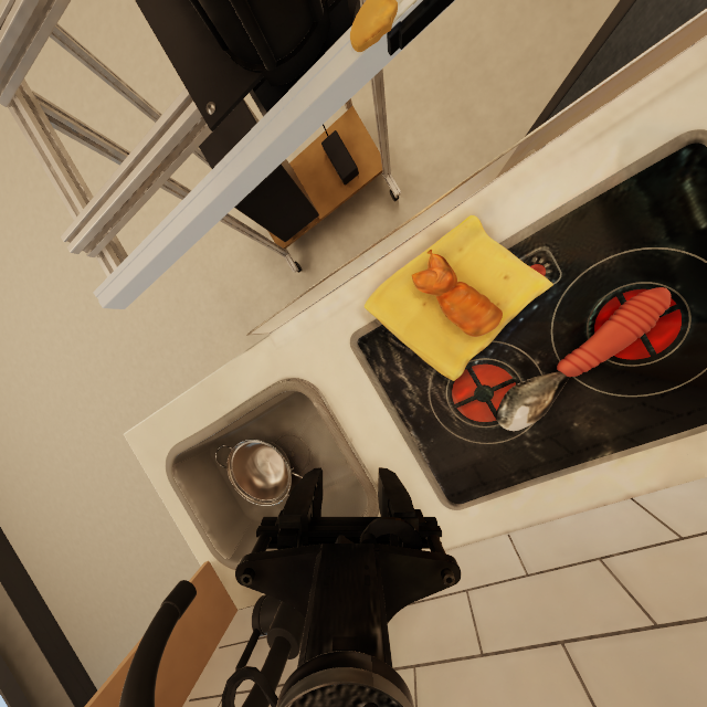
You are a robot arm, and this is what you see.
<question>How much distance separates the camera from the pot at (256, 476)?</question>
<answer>Its depth is about 13.3 in.</answer>
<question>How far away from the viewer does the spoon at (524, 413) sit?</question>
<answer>I'd say 7.1 in.</answer>
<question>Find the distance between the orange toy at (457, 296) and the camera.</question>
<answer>Approximately 6.6 in.</answer>
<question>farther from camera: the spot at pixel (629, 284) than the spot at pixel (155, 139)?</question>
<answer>No</answer>
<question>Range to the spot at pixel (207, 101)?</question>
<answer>Maybe 7.0 in.</answer>
